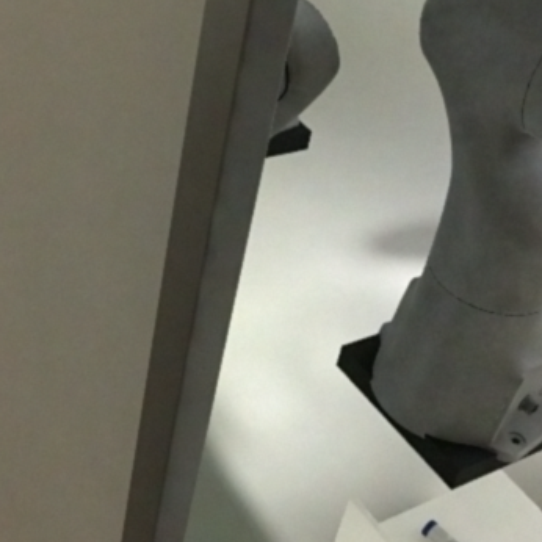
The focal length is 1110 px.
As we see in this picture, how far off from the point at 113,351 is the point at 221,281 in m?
0.128

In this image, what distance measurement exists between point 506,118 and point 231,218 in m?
0.447

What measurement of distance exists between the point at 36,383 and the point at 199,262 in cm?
27.8

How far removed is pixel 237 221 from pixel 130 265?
0.328ft

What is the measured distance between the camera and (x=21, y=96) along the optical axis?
24.12 inches

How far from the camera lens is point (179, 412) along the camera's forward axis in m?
0.497

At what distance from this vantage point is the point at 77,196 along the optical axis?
0.566 meters

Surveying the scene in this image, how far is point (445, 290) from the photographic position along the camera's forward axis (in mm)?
916

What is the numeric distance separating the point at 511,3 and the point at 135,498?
46.0cm

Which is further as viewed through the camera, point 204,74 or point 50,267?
point 50,267

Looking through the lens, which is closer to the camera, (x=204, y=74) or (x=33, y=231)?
(x=204, y=74)

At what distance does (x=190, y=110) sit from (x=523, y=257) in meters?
0.495

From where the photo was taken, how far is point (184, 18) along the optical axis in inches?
16.99

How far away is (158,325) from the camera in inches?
19.46

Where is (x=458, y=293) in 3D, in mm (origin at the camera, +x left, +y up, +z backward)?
(-152, -19, -907)

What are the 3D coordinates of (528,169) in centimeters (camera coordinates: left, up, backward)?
(-20.0, 7.8, -87.1)

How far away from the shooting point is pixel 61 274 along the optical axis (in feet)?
2.000

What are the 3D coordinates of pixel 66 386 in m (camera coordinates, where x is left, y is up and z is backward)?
(0.118, -0.067, -0.638)

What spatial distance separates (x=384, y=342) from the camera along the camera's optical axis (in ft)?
3.392

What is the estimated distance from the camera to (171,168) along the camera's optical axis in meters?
0.465
